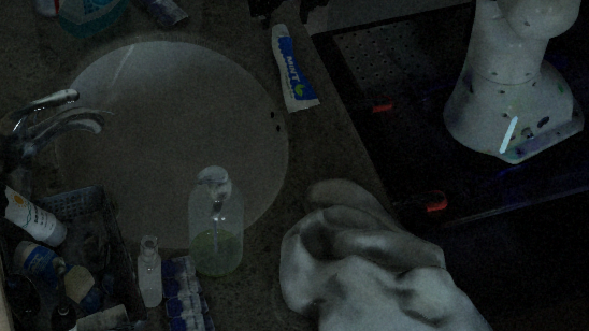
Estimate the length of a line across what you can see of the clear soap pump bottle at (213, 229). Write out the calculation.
Physical span ≈ 7.2 cm
Edge pixels: (188, 229), (243, 229)
Apparent span = 243 - 188 = 55 px
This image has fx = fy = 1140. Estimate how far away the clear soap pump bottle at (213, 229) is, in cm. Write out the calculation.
Depth = focal length · physical span / apparent span = 1140 · 7.2 / 55 = 149.2 cm
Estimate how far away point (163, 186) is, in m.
1.822
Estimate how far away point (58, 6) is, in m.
1.882
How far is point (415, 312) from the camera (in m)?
1.467
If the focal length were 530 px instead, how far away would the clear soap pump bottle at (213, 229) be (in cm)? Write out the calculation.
Depth = focal length · physical span / apparent span = 530 · 7.2 / 55 = 69.4 cm
